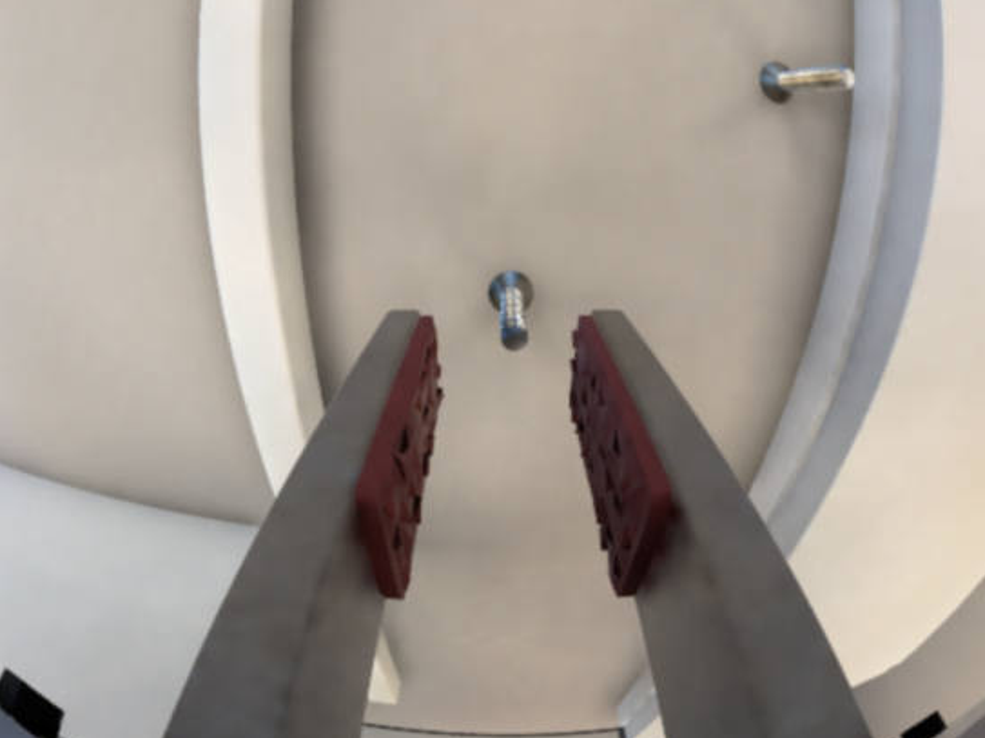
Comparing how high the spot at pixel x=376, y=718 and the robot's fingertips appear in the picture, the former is lower.
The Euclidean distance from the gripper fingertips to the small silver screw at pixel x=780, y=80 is 8.6 cm.
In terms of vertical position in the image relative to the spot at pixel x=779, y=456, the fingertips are further up.
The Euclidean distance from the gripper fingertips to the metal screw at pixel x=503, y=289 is 2.8 cm.
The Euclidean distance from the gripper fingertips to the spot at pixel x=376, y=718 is 31.6 cm.
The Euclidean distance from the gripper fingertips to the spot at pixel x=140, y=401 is 12.9 cm.
